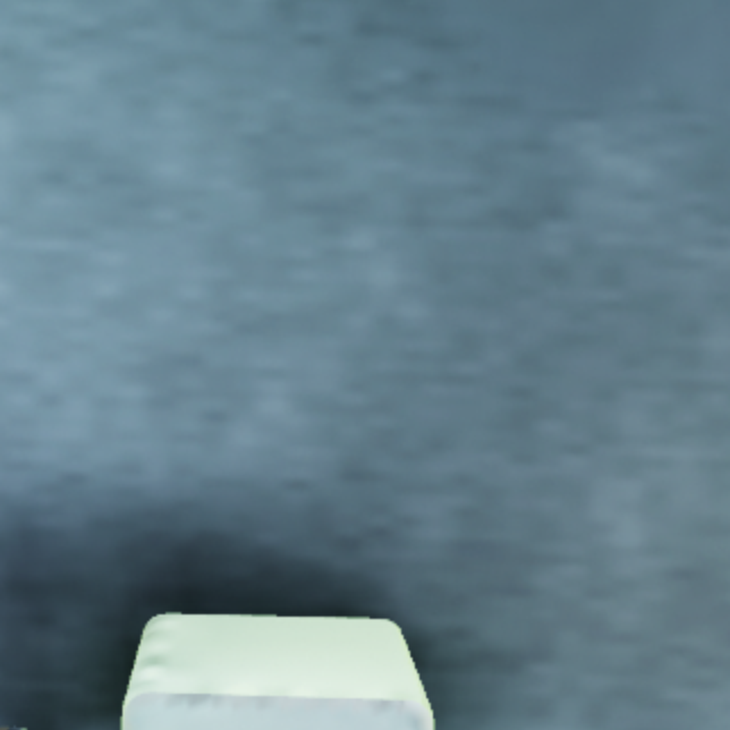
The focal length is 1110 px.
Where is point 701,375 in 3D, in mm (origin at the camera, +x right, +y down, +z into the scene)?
(48, 1, 164)

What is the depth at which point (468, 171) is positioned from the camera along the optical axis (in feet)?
0.52

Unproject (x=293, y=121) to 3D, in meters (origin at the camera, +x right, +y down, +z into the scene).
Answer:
(-0.010, -0.035, 0.157)

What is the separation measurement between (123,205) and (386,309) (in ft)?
0.13

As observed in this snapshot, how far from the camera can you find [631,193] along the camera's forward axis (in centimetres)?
16.1

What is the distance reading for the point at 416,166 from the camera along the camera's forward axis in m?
0.16

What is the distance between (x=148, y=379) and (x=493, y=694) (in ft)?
0.22

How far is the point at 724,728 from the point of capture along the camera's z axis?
0.547ft

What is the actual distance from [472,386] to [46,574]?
6.7 centimetres

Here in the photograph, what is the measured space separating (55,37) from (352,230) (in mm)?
51

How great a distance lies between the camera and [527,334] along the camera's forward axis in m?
0.16

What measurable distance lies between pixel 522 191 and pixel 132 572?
0.258 ft

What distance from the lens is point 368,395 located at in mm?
160

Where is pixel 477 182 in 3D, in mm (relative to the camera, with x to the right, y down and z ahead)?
(16, -26, 160)

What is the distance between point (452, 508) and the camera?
16.2cm

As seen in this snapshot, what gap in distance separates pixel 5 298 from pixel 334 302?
0.05 meters

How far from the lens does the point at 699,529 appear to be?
0.541 ft

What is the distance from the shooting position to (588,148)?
16.0 cm
